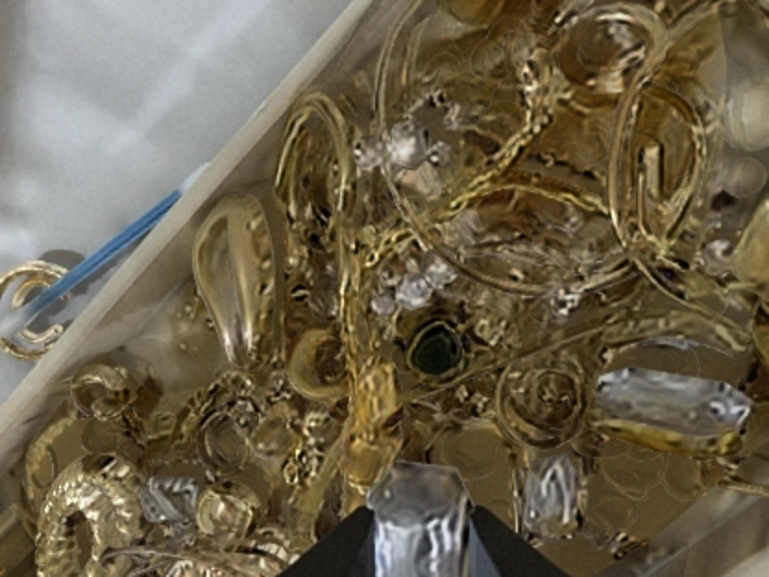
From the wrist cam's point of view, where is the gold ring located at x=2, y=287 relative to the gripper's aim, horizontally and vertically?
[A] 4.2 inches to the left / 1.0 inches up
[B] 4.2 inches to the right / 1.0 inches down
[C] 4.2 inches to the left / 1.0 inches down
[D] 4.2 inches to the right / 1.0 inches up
A
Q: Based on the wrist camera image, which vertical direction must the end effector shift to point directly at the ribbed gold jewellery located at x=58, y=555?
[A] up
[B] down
B
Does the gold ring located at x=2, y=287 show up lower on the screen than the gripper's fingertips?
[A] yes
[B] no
B
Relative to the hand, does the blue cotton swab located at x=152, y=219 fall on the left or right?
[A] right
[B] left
B
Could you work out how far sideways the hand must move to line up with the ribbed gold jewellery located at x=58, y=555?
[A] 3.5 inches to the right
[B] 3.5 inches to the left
B
